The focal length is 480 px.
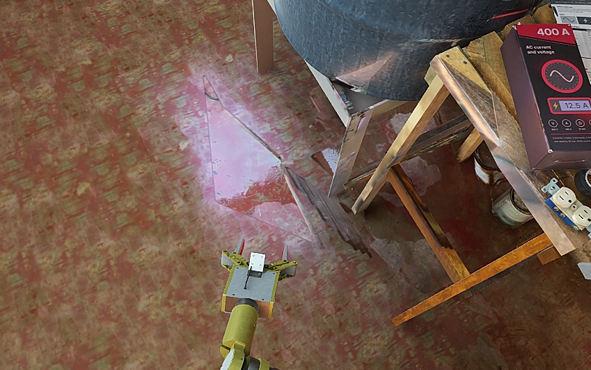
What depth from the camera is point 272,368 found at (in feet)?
2.459

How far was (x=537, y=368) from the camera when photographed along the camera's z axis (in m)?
1.411

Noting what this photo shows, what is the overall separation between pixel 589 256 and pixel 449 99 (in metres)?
0.691

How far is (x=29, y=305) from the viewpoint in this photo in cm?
144.4

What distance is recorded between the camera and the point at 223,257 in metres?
0.985

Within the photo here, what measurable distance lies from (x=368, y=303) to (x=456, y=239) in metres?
0.361

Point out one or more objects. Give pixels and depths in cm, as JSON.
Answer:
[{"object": "metal can", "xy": [505, 219], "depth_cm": 153.0}]

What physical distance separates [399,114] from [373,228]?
0.435m

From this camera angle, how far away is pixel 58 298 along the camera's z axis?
145.3cm

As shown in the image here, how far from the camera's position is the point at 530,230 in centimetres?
156.4

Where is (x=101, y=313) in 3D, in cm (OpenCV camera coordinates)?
(-57.0, 37.6, 144.2)

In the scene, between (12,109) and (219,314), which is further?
(12,109)

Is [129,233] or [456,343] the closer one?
[456,343]

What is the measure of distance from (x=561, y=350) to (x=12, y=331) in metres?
1.618

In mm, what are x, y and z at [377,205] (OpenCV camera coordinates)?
(270, 68, 1579)

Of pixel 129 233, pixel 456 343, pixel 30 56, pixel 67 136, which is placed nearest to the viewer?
pixel 456 343

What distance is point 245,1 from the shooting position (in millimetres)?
1867

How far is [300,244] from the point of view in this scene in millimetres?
1525
